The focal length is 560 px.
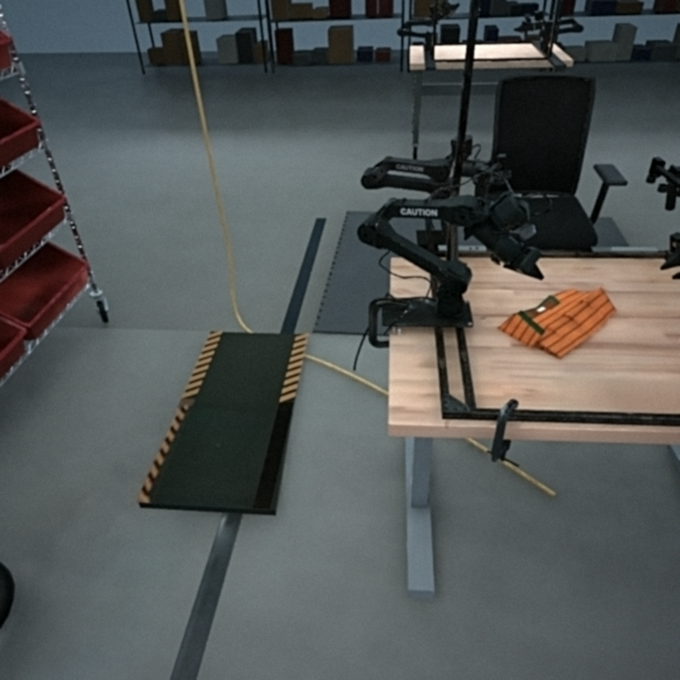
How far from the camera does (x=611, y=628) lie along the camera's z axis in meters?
1.636

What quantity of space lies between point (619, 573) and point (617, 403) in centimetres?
83.2

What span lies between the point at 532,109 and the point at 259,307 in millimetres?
1730

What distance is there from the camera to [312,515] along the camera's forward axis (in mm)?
1974

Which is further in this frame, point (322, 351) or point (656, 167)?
point (322, 351)

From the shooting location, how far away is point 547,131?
9.350 ft

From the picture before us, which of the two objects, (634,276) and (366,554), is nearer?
(634,276)

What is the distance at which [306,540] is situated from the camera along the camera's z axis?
1.895 m

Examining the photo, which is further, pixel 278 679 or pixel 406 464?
pixel 406 464

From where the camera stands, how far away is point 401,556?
1.839 metres

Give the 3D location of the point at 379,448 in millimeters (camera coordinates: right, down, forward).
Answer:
(156, 428, 2219)

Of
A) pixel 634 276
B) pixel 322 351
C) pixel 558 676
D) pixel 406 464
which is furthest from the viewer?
pixel 322 351

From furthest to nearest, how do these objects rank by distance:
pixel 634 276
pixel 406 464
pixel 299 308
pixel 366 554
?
pixel 299 308
pixel 406 464
pixel 366 554
pixel 634 276

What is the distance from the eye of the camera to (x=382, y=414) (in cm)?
237.0

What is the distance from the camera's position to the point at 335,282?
3.235m

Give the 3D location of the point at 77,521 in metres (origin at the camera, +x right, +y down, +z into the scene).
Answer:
(-0.925, 0.641, 1.979)

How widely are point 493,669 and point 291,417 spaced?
3.846 ft

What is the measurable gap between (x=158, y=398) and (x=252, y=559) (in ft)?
3.093

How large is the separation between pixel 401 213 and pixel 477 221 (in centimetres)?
19.0

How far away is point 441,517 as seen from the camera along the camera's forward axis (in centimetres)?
195.5

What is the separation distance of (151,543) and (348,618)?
714 mm

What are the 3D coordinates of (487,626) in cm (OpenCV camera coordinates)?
(43.3, 84.1, 164.9)

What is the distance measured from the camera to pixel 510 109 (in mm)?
2815
